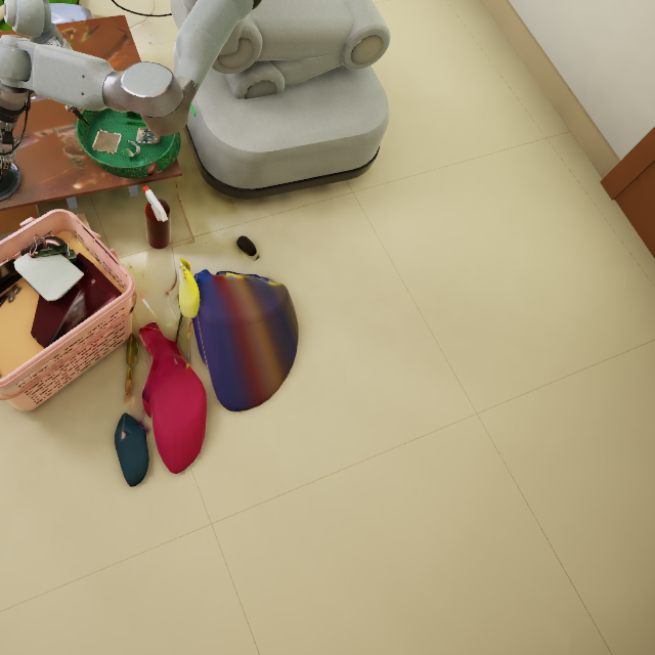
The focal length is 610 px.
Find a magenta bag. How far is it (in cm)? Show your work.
Position in the image: (180, 402)
Edges: (149, 323), (194, 460)
Size in pixels = sqrt((194 - 149)^2 + (460 - 323)^2) = 144 px
Real size: about 39.6 cm
Distance = focal length * real size / size in pixels = 610 * 39.6 / 144 = 167.8 cm
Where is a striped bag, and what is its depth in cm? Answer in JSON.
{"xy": [231, 311], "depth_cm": 161.3}
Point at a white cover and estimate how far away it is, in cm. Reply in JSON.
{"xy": [48, 272], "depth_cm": 147.0}
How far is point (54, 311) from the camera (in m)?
1.47
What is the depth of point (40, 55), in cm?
120.6
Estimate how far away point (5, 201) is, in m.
1.62
